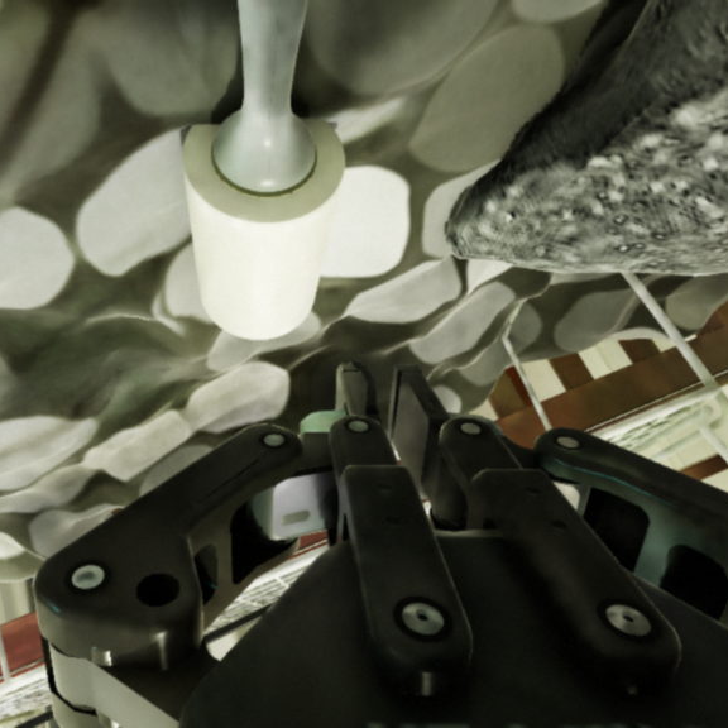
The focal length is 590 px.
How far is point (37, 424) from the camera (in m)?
0.369
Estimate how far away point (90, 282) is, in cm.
28.1
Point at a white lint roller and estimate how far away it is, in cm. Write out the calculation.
Position in the image: (288, 186)
Edge pixels: (183, 169), (345, 169)
Apparent size = 345 − 183 = 162 px
Real size ≈ 6.0 cm
Depth = focal length × real size / apparent size = 590 × 6.0 / 162 = 21.9 cm
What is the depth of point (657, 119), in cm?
22.3
